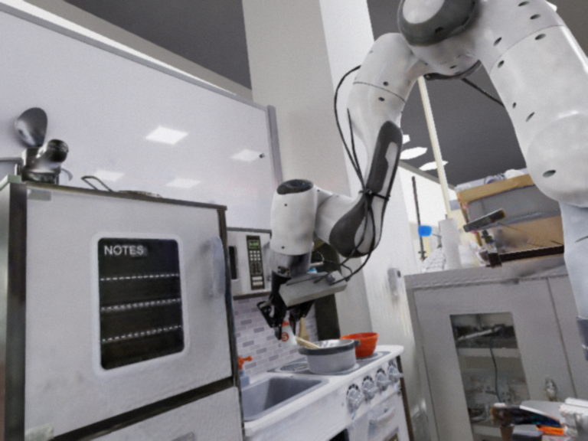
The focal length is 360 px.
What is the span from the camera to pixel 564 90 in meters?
0.461

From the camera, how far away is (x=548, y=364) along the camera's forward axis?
3.562 feet

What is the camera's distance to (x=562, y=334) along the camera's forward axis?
106.9cm

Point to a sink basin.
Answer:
[262, 404]

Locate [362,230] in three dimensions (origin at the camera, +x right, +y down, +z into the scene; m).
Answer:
(0.122, 0.018, 0.645)

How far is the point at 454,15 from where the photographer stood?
54.0 cm

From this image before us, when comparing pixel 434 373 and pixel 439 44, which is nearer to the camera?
pixel 439 44

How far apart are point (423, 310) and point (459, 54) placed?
38.16 inches

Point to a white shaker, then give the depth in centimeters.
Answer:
(286,330), 80.4 centimeters

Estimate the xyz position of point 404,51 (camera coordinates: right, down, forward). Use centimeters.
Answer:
(19.9, -30.4, 65.1)

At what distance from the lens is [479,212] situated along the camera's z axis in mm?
1258

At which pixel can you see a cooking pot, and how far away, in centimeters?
[325,357], 85.5 centimeters

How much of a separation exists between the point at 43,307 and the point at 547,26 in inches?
29.00

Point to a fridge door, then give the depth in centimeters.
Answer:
(114, 279), 47.5 centimeters

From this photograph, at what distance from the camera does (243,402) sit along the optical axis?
79.9cm

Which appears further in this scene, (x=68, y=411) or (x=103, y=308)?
(x=103, y=308)

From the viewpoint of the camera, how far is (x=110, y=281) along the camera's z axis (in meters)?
0.471

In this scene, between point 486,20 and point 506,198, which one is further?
point 506,198

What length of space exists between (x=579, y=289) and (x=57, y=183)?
775 mm

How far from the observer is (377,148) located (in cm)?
64.6

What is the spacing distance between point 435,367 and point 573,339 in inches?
17.00
